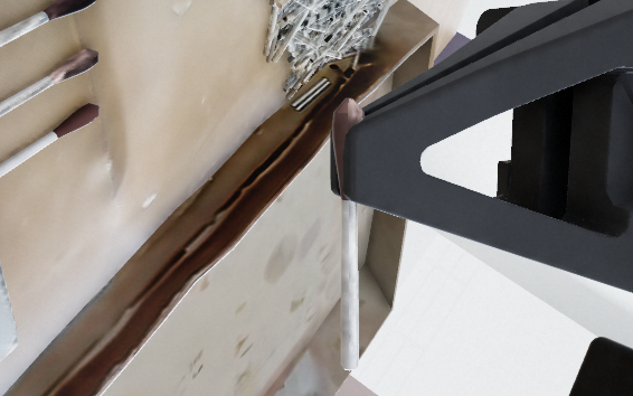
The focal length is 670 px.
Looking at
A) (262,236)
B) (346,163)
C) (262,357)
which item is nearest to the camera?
(346,163)

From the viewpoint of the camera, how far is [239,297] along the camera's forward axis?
45.6 cm

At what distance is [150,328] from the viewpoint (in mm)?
324

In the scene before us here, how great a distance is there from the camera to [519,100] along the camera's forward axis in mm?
137

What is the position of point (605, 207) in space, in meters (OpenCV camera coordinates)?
(0.064, 0.002, 0.150)

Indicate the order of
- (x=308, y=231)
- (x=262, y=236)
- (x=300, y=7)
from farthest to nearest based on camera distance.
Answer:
1. (x=308, y=231)
2. (x=262, y=236)
3. (x=300, y=7)

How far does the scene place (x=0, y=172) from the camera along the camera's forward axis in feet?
0.70

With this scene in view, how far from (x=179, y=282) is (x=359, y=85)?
16.0cm

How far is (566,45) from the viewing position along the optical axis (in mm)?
136

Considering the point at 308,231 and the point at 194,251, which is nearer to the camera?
the point at 194,251

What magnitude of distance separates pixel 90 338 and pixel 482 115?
0.25 m

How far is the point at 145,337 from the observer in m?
0.32

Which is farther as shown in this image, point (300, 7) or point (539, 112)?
point (300, 7)

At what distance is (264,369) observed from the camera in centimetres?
55.0

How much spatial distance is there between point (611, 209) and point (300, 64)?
0.783 ft

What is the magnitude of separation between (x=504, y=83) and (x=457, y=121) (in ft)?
0.04

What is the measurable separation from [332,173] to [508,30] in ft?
0.19

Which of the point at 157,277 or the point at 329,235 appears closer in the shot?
the point at 157,277

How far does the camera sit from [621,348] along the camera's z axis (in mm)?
202

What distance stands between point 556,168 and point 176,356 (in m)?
0.31

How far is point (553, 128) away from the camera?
165mm

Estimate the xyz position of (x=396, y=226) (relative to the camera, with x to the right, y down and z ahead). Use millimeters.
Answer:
(68, 24, 580)

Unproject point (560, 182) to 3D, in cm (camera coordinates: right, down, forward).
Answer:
(6.1, -0.4, 17.0)
